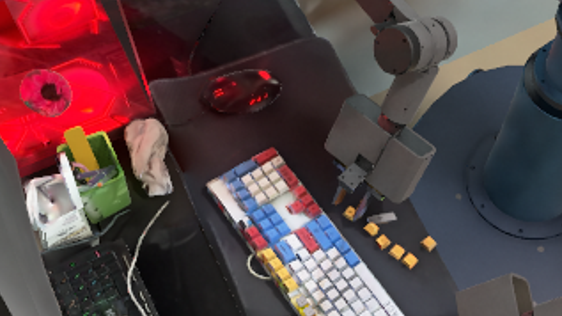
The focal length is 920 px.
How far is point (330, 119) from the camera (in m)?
1.445
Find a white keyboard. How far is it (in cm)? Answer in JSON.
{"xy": [293, 263], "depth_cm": 129.9}
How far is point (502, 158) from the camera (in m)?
1.705
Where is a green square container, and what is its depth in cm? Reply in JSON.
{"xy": [114, 190], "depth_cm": 132.3}
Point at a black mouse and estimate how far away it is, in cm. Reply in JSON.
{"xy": [233, 98], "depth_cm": 144.1}
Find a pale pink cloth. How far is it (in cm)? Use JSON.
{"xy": [149, 167], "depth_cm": 138.1}
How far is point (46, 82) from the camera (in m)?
1.233
